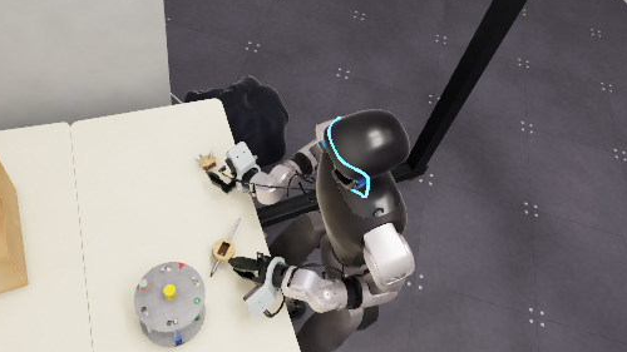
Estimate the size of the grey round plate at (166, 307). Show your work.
Real size ~ 13.4 cm
Edge pixels: (134, 296), (205, 296)
Size in pixels = 205 - 134 = 71 px
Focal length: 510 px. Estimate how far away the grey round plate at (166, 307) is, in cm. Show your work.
Depth = focal length * real size / size in pixels = 510 * 13.4 / 71 = 96.3 cm
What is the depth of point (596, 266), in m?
2.20
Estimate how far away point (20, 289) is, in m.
1.06
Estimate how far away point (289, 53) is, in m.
2.70
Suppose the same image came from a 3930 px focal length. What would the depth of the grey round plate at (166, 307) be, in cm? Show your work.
Depth = focal length * real size / size in pixels = 3930 * 13.4 / 71 = 741.7 cm
